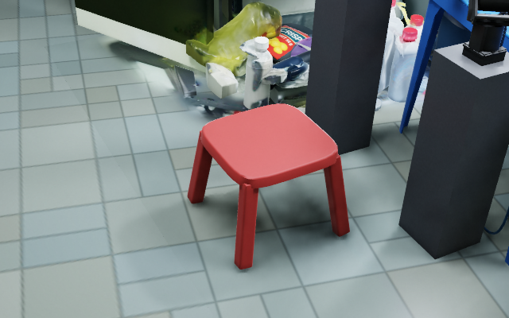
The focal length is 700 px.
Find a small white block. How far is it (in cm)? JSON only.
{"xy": [228, 87], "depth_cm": 223.7}
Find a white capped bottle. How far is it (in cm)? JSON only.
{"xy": [264, 59], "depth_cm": 209.0}
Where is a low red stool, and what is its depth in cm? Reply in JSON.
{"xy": [273, 155], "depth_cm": 156.8}
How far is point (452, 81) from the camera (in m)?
1.454
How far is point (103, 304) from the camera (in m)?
1.502
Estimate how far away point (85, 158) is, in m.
1.941
